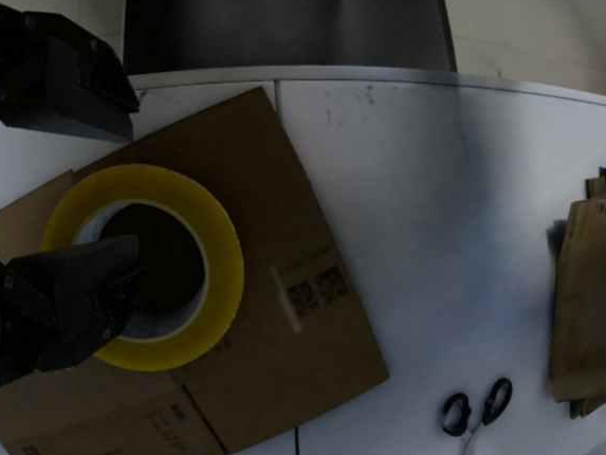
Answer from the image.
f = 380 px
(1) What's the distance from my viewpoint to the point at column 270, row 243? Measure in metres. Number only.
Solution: 0.248
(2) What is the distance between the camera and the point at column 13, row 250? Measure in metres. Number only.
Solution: 0.209
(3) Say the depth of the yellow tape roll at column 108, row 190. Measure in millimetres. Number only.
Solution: 181
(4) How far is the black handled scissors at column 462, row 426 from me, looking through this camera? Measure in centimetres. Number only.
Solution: 30.2
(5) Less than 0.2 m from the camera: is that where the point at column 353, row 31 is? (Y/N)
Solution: N
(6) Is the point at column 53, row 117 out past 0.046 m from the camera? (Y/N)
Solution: Y
